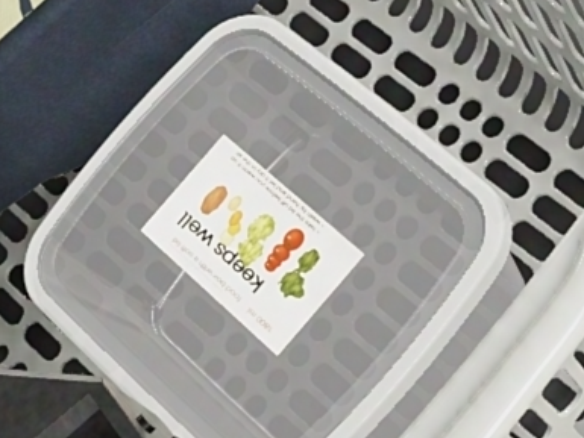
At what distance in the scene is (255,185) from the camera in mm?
986

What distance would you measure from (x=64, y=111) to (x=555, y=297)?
42.1cm

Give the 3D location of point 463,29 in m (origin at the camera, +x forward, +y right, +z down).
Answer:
(1.059, 0.074, -0.082)

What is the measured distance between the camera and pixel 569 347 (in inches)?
28.03

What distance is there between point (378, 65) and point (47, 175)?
161 mm

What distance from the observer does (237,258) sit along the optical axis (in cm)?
97.6

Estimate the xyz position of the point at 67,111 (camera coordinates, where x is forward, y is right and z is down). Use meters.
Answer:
(1.093, -0.100, -0.048)

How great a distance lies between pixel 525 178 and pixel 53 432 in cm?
51.1

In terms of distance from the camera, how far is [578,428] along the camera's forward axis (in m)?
0.967

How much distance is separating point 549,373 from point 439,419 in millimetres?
37

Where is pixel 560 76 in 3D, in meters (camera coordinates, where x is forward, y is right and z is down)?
(1.010, 0.111, -0.059)

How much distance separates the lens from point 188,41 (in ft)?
3.596

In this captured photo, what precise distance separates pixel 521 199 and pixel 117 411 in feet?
1.663

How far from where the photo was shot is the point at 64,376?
54.5 cm

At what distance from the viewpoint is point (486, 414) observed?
2.334ft

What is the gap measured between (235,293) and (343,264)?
0.047 meters

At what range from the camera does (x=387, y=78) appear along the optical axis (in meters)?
1.088

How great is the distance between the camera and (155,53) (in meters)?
1.093
